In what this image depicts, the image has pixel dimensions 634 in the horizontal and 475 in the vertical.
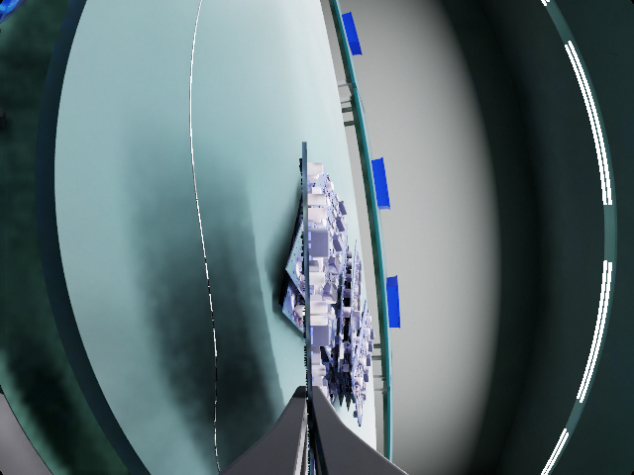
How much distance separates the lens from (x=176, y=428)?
0.297 ft

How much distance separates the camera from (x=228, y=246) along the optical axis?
0.519 ft

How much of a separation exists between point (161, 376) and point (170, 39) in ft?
0.563

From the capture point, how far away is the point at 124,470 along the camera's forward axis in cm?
48.4

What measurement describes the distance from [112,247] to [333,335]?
0.210m

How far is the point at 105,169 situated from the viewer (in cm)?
7.9

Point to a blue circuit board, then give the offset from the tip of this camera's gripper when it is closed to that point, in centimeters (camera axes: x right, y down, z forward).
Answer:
[313,254], offset (0.2, -5.7, 0.7)

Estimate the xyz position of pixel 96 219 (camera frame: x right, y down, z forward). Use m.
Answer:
(-0.079, -0.007, 0.075)

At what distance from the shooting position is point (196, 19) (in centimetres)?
12.4

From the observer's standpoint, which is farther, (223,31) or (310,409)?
(223,31)

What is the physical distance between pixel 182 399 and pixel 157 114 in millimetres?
135

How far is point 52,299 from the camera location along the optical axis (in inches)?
2.65

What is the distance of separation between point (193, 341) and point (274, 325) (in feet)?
0.306

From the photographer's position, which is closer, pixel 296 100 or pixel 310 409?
pixel 310 409

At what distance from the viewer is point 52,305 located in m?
0.068

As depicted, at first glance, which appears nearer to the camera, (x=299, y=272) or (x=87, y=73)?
(x=87, y=73)

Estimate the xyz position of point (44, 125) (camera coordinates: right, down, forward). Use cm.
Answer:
(-10.6, -4.4, 6.0)

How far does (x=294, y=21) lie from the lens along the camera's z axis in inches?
14.07
